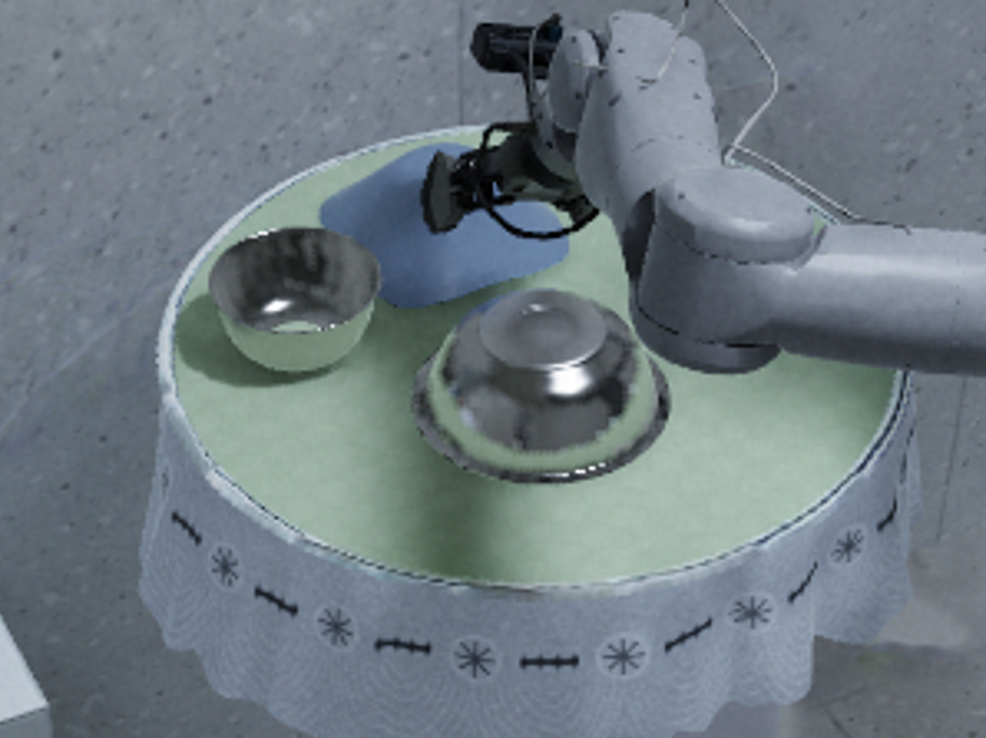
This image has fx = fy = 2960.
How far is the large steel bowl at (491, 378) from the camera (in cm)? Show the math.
Physical size ≈ 17.5 cm
Edges: (468, 469), (620, 317)
Size in pixels = sqrt((620 - 468)^2 + (469 - 317)^2) = 215 px
Distance from the camera = focal length * physical size / size in pixels = 2960 * 17.5 / 215 = 240.9 cm
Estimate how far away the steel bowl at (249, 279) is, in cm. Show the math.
Physical size ≈ 13.6 cm
Edges: (211, 297), (373, 297)
Size in pixels = 373 - 211 = 162 px
Distance from the camera = focal length * physical size / size in pixels = 2960 * 13.6 / 162 = 248.5 cm
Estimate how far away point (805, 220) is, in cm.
188.2
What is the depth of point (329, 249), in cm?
250.3
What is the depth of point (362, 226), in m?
2.562
